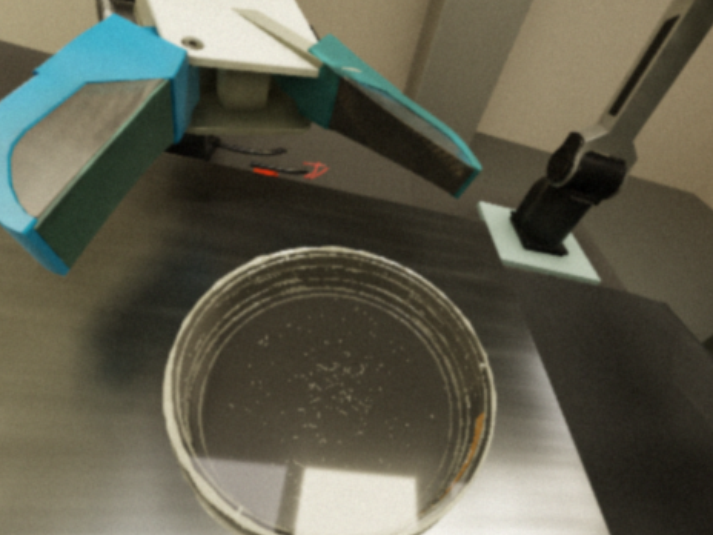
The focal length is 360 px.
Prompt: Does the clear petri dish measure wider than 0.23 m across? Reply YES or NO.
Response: NO

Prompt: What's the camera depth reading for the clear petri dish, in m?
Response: 0.097

